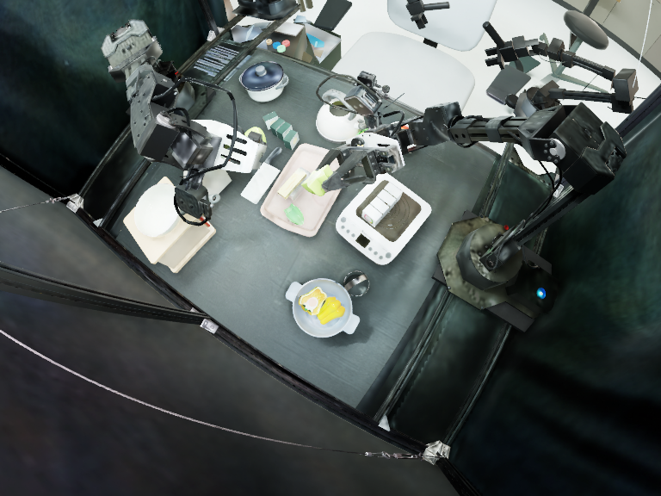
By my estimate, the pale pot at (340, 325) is 658 millimetres from the camera.
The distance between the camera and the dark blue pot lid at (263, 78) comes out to 777 millimetres.
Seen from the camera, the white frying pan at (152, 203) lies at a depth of 648 millimetres.
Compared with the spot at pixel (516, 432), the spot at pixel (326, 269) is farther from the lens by 316 millimetres.
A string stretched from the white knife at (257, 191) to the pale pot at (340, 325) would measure 371 millimetres.
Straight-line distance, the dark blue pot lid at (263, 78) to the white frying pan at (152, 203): 437 millimetres.
